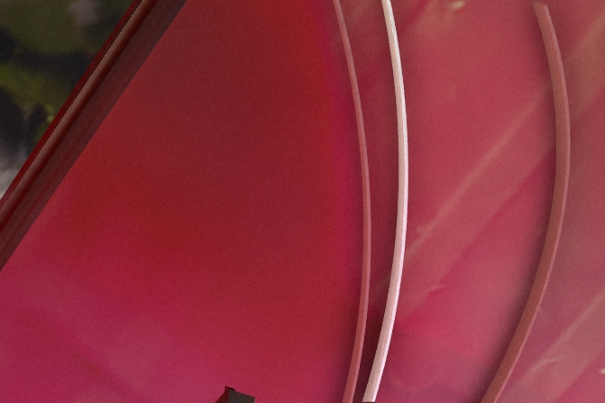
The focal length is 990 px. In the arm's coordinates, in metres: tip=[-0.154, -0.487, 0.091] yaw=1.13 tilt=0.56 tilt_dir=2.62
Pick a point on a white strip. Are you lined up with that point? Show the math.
White strip: at (388, 327)
Spot straight below the gripper: (286, 260)
Offset right in the picture ≈ 0.022 m
Offset up in the picture ≈ -0.012 m
Picture right, in the arm's axes = (cos(yaw), sin(yaw)) = (cos(1.13), sin(1.13)) = (0.427, 0.904)
Picture up, in the arm's axes = (-sin(yaw), cos(yaw)) = (-0.904, 0.427)
Move = offset right · picture right + offset up · picture up = 0.022 · (0.427, 0.904) + (-0.012) · (-0.904, 0.427) = (0.020, 0.015) m
New position = tip + move = (-0.154, -0.487) + (0.020, 0.015) = (-0.134, -0.472) m
Distance to move = √(0.020² + 0.015²) = 0.025 m
Lined up (within 0.02 m)? 0.025 ≥ 0.02, so no
